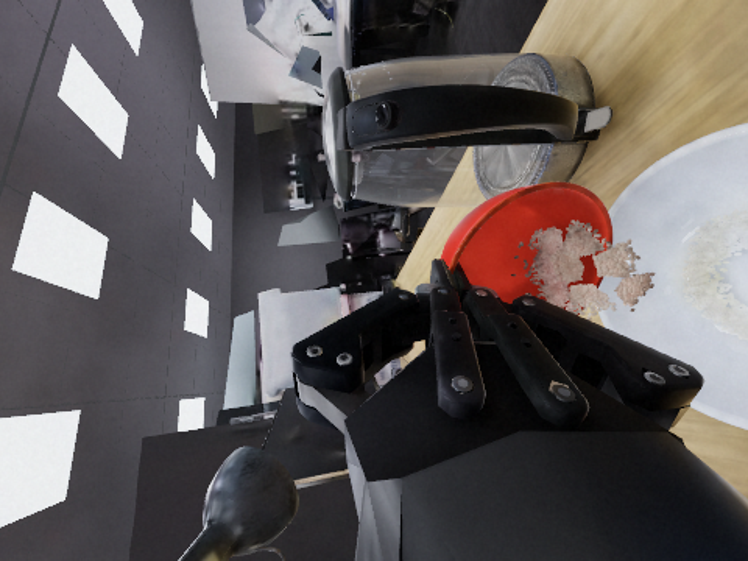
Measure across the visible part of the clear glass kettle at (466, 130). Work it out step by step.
True size ~ 24.5 cm
Opposite edges: (322, 136), (607, 125)
Size in the image = sqrt((607 - 322)**2 + (136 - 125)**2) = 285 px
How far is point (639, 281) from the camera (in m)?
0.169
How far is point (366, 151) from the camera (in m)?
0.265
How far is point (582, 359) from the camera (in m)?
0.116
